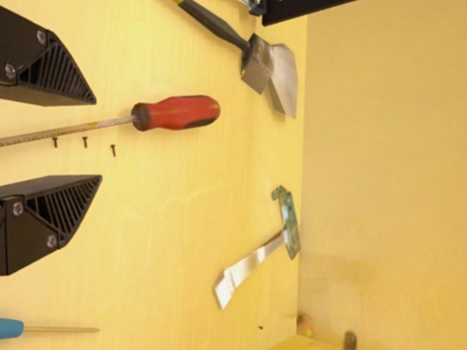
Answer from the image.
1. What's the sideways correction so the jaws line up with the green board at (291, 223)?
134 mm to the right
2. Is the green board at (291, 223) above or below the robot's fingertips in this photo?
below
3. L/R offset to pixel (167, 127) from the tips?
23 mm to the right
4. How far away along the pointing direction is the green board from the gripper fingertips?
281 mm
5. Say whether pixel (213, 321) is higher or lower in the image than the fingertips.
lower
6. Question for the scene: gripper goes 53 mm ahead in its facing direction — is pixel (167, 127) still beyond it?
yes
